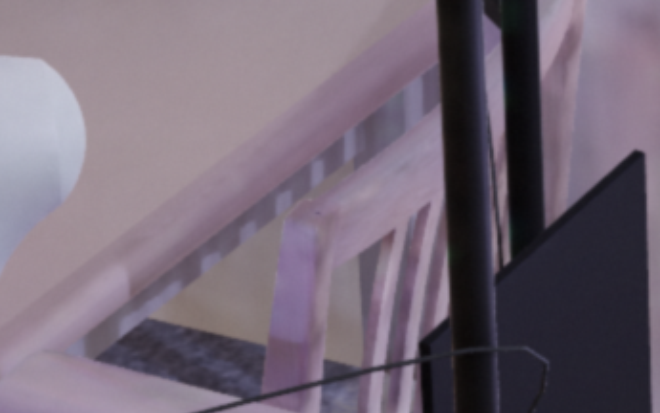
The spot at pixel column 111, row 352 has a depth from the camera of 4.86 m.
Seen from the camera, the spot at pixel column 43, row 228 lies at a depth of 4.41 m.
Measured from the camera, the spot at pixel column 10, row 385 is 4.14 m away.
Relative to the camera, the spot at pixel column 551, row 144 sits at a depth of 4.63 m.
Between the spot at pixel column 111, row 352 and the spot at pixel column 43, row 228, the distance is 0.46 m.
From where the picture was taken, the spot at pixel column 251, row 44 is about 4.63 m away.
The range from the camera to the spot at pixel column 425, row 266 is 4.39 m.
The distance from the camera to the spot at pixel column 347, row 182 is 4.24 m.
